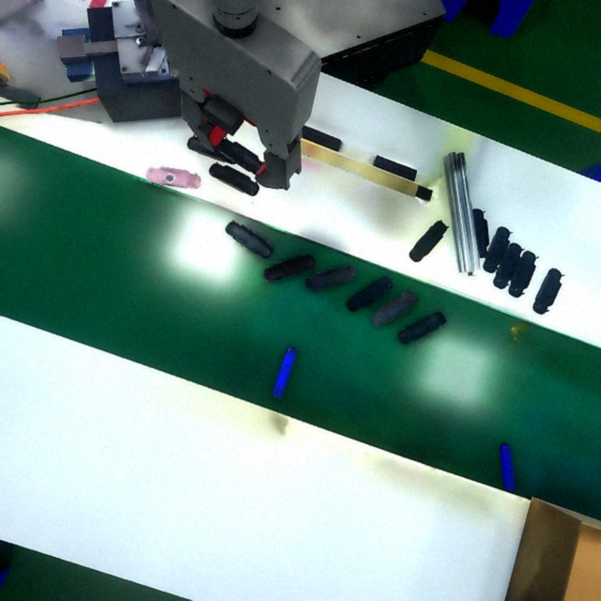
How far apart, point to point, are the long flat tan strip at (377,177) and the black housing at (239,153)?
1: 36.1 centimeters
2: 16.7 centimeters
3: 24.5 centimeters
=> 3
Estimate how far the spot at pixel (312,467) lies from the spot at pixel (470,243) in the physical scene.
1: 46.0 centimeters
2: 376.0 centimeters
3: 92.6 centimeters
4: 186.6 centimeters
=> 1
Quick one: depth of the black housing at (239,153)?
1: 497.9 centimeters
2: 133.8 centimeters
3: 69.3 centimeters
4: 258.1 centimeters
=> 3
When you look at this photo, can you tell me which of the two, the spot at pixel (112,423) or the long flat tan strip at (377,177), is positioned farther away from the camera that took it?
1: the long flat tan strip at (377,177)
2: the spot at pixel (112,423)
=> 1
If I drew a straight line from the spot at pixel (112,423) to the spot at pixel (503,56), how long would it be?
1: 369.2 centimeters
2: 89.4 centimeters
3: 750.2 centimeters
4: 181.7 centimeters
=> 4
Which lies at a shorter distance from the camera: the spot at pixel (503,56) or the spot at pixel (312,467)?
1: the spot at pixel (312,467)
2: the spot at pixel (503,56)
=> 1
